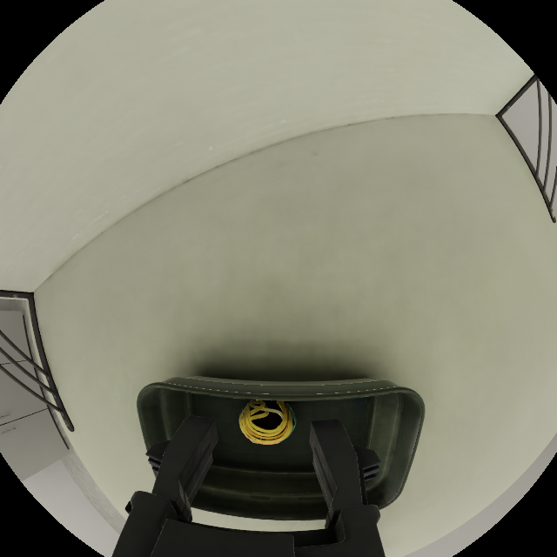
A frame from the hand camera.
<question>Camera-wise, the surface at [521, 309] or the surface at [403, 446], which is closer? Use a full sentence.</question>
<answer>Between the surface at [521, 309] and the surface at [403, 446], the one more in the foreground is the surface at [403, 446].</answer>
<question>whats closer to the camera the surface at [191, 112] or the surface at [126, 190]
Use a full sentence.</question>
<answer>Of the surface at [191, 112] and the surface at [126, 190], the one in front from the camera's view is the surface at [191, 112].</answer>
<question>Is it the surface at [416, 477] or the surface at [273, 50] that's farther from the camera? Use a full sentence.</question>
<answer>Comparing the surface at [273, 50] and the surface at [416, 477], the more distant object is the surface at [416, 477].</answer>
